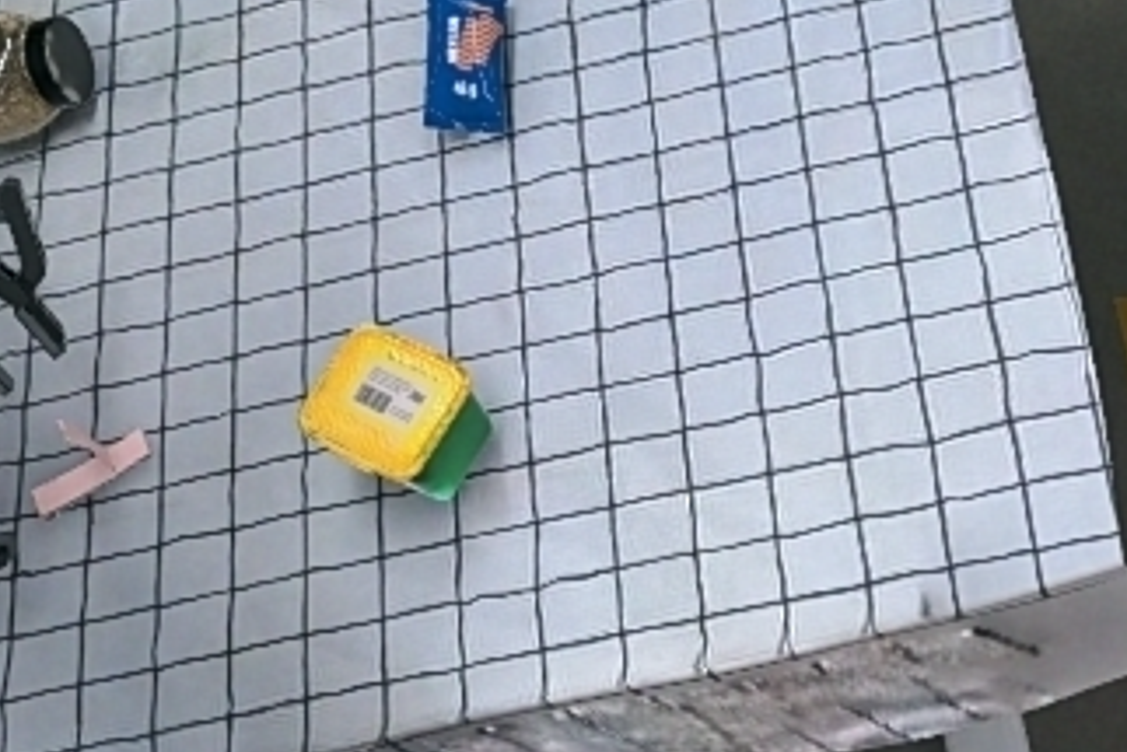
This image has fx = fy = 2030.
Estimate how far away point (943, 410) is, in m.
1.149
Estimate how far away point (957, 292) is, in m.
1.182
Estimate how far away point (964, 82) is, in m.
1.246
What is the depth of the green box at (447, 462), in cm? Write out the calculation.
Actual size ≈ 5.7 cm
Endpoints: (427, 492), (484, 409)
Size in the image = √((484 − 427)² + (492 − 409)²) = 101 px
Distance from the camera = focal length × actual size ÷ size in the image = 2030 × 5.7 ÷ 101 = 114.6 cm
